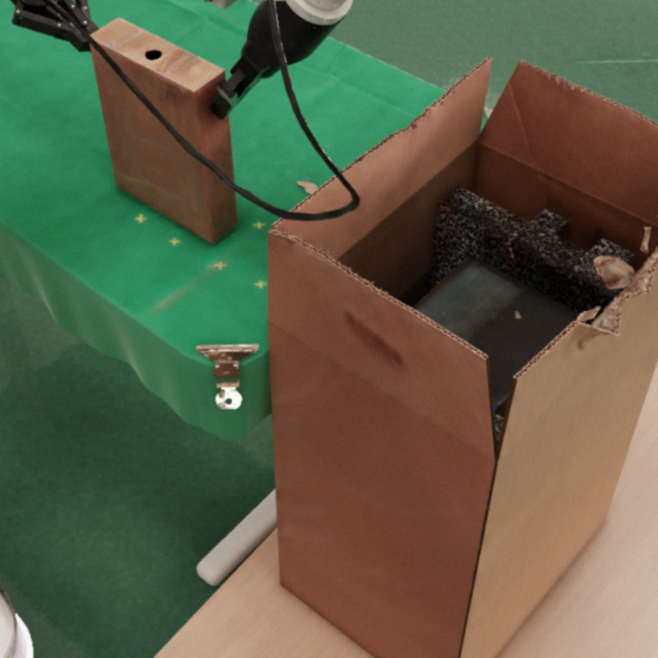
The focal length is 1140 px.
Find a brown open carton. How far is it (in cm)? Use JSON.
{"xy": [383, 378], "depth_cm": 118.4}
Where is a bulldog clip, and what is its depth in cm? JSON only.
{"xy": [226, 371], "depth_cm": 130.3}
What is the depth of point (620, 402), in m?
1.42
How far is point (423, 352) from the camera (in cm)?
111.4
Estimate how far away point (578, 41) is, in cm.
294.9
